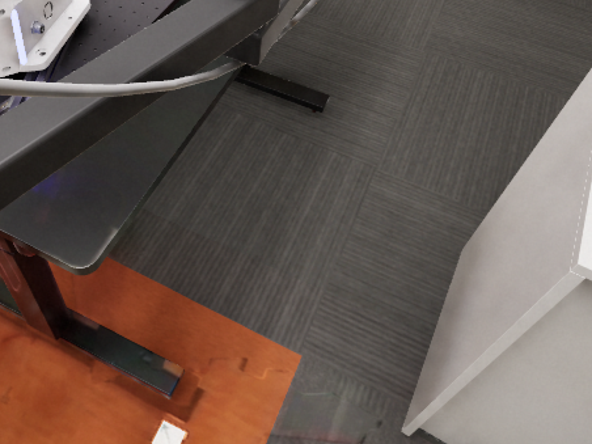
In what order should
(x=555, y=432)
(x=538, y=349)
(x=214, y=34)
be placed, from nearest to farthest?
(x=214, y=34) < (x=538, y=349) < (x=555, y=432)

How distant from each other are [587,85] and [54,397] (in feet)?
3.962

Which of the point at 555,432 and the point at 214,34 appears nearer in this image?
the point at 214,34

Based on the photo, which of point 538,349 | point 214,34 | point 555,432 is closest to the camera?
point 214,34

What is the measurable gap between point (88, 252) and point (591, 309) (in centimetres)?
62.5

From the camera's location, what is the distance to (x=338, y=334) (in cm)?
141.6

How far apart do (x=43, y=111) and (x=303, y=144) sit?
1.555 m

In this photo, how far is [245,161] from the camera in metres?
1.651

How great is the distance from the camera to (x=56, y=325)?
3.910ft

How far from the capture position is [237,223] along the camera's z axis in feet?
5.038

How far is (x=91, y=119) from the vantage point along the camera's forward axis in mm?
186

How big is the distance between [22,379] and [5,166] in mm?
1243

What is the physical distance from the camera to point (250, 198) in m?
1.584

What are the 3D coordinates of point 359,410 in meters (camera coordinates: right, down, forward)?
(0.126, 0.392, 1.332)

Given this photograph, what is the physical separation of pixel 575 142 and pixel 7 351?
1.207 metres

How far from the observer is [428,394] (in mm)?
1189

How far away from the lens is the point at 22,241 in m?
0.607

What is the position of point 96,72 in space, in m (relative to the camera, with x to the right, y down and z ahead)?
(-0.072, -0.054, 0.191)

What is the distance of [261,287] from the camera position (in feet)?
4.751

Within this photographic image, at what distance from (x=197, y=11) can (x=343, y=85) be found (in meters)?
1.718

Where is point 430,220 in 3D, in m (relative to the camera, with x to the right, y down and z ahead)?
(0.359, -0.017, 1.632)
